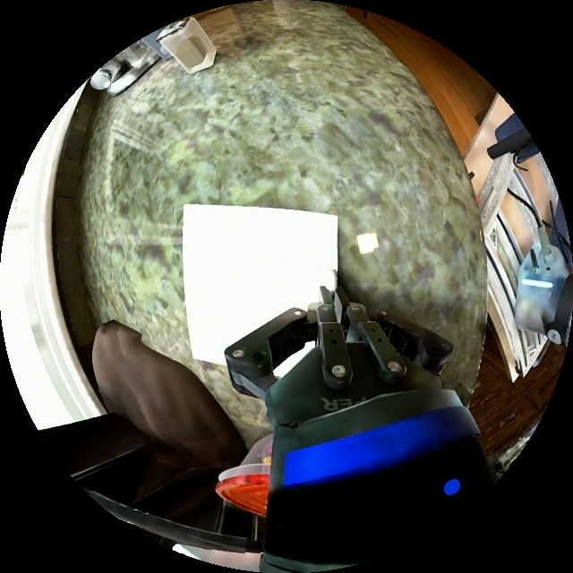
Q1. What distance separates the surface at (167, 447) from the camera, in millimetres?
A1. Close to 183 millimetres.

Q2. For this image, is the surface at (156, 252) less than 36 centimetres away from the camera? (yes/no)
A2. yes

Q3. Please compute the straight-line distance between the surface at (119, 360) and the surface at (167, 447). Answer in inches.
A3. ~5.7 inches

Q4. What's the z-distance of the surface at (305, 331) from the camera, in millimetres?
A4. The surface at (305, 331) sits about 124 millimetres away.

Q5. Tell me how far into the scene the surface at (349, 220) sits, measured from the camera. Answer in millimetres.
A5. The surface at (349, 220) sits about 162 millimetres away.

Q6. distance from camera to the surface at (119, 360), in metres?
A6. 0.198 metres from the camera.

